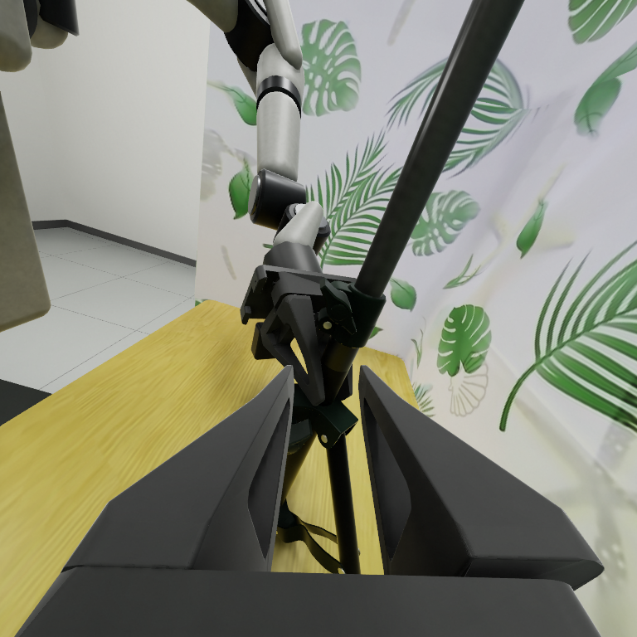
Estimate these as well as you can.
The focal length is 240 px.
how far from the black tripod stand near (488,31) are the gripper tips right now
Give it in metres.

~0.151 metres

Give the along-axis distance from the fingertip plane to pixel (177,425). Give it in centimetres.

~13.5 centimetres

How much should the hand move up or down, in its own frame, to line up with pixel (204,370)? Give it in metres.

down by 0.224 metres

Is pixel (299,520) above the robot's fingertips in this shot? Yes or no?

no

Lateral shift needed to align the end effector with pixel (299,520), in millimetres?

left by 26 millimetres

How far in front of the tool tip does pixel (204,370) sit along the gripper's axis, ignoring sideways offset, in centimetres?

~25.4 centimetres

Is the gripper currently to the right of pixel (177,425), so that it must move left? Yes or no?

yes

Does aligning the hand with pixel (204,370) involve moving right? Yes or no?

no

